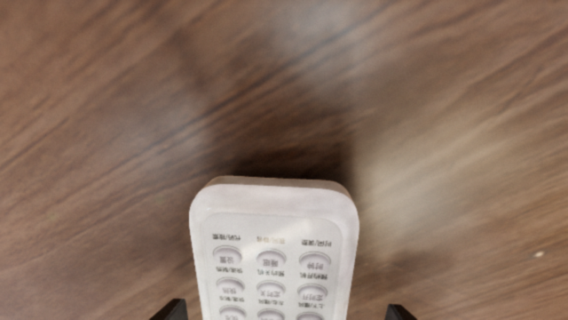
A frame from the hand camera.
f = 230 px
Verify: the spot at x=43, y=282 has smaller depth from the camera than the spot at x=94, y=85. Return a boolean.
false
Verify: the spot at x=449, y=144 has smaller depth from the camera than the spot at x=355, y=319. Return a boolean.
true
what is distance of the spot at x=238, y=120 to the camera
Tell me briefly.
About 77 millimeters from the camera.
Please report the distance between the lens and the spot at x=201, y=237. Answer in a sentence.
The depth is 66 millimeters.
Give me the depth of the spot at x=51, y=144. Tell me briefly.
Roughly 86 millimeters from the viewpoint.
